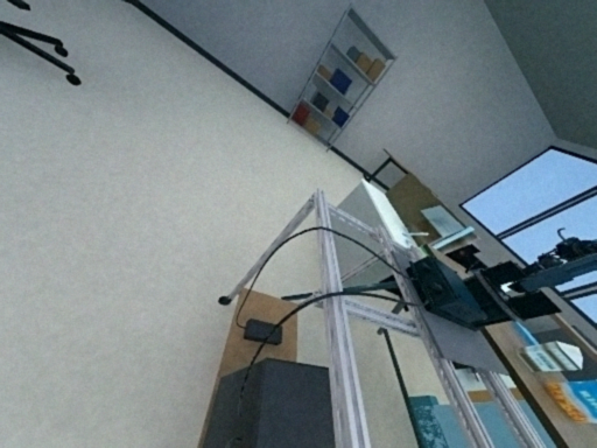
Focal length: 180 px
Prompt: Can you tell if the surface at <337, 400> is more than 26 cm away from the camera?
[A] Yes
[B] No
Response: B

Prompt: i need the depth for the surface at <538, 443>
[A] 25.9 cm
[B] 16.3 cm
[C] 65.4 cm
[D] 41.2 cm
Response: A

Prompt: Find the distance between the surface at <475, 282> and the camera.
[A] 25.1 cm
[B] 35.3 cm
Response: B

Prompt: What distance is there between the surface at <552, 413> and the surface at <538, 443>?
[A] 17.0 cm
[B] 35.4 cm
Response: A

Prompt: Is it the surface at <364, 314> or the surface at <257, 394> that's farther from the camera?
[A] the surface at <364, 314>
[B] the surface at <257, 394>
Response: B

